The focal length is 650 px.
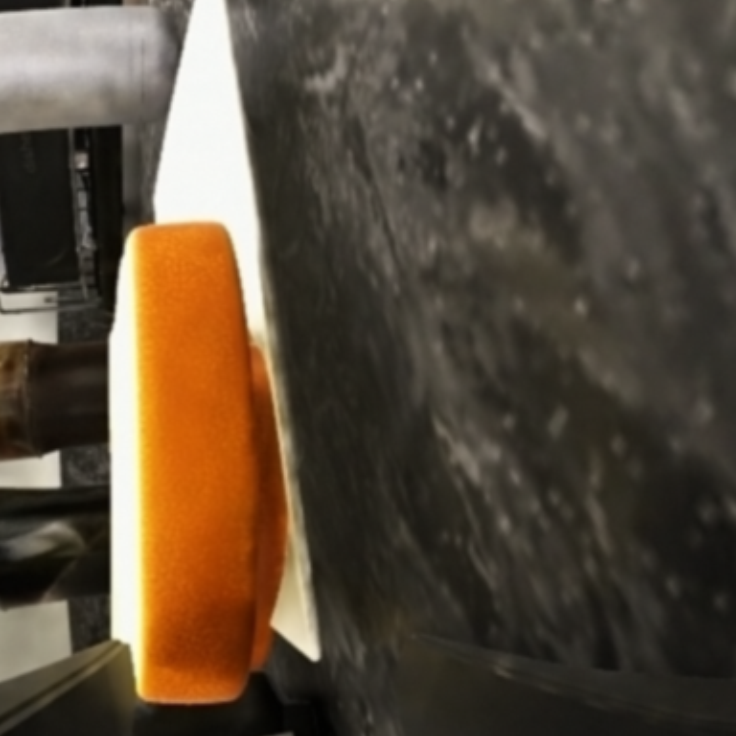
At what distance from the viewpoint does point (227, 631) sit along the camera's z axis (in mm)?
96

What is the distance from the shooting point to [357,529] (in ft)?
0.478

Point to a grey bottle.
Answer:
(71,52)

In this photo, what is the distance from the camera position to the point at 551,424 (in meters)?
0.081

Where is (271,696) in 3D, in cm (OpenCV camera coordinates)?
(-2.4, 9.2, 16.6)

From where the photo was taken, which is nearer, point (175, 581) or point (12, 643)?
point (175, 581)

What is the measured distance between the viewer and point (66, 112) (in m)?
0.303

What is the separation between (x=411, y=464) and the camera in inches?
4.67

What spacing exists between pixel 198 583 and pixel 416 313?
57mm

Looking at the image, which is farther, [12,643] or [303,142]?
[12,643]

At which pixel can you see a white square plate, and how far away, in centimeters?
(217, 142), 20.0 centimeters

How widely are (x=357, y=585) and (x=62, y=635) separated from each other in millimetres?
447

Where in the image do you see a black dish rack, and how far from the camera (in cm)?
[18,179], 55.8 cm

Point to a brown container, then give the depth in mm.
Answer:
(46, 401), 394 mm

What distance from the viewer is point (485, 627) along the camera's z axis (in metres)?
0.097

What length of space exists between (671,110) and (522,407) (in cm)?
4.3

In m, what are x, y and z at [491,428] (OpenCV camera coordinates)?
(0.018, 0.009, 0.094)

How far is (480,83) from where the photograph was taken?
8.5cm

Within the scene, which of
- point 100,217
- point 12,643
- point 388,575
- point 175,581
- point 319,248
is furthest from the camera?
point 100,217

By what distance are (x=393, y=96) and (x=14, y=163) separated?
0.577 m

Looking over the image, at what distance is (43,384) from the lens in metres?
0.394
